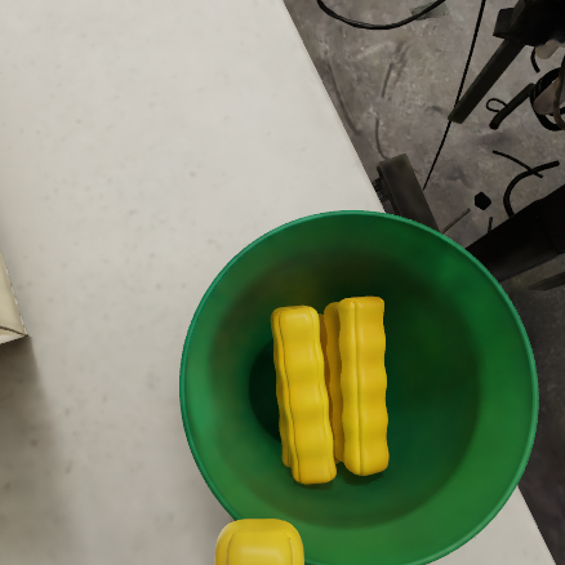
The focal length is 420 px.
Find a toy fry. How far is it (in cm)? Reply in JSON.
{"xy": [303, 383], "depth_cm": 12.0}
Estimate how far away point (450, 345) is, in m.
0.118
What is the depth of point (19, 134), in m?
0.184
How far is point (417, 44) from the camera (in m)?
1.162
